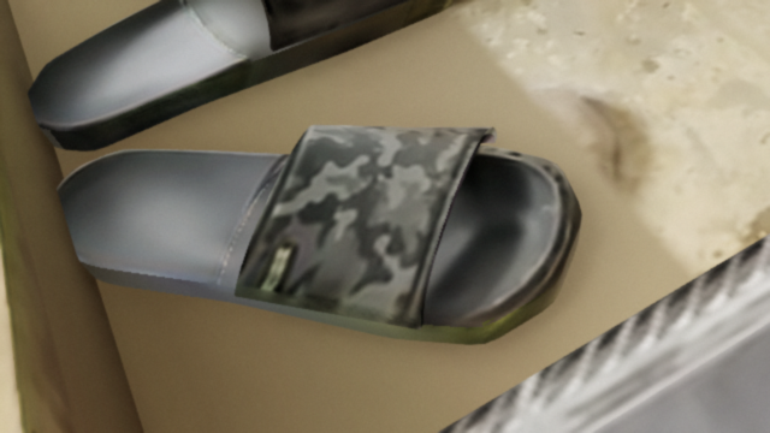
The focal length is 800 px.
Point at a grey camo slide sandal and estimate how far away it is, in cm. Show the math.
Pixel: (193, 227)
Opposite edges: (68, 229), (579, 238)
Apparent size = sqrt((579 - 68)^2 + (238 - 229)^2) = 511 px
True size ≈ 27.8 cm
Distance from the camera = focal length * true size / apparent size = 800 * 27.8 / 511 = 43.5 cm
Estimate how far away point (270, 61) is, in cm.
50.3
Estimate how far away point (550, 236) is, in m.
0.400
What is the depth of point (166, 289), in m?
0.435
